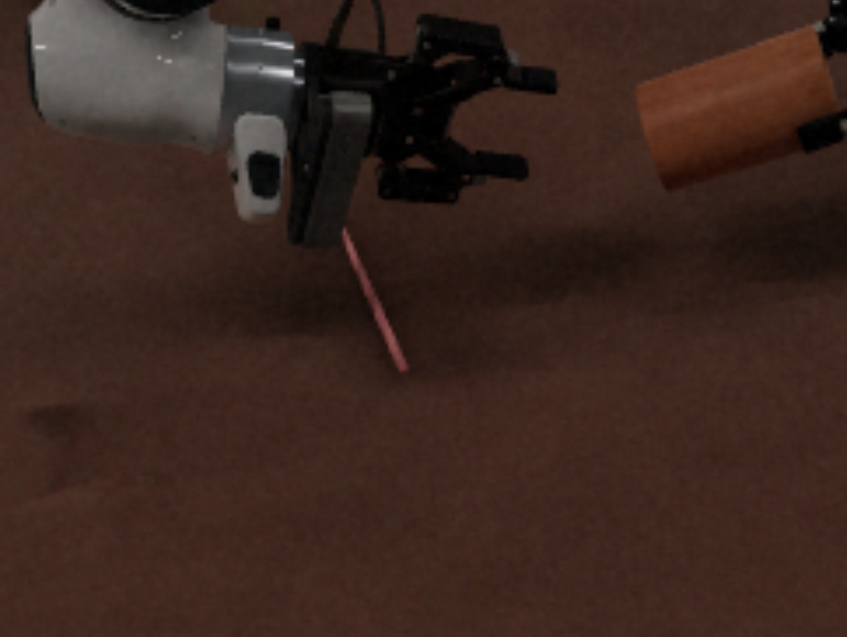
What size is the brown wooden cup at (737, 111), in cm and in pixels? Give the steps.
Real span ≈ 12.6 cm
Edge pixels: (647, 141), (832, 80)
Span in pixels = √((832 − 647)² + (141 − 80)²) = 195 px
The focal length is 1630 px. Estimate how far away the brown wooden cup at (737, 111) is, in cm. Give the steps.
Depth = focal length × real span ÷ span in pixels = 1630 × 12.6 ÷ 195 = 105.3 cm
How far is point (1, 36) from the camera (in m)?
1.643
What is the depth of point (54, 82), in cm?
106.8
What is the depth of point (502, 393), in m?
1.222
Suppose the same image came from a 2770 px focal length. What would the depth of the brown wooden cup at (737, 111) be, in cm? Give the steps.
Depth = focal length × real span ÷ span in pixels = 2770 × 12.6 ÷ 195 = 179.0 cm
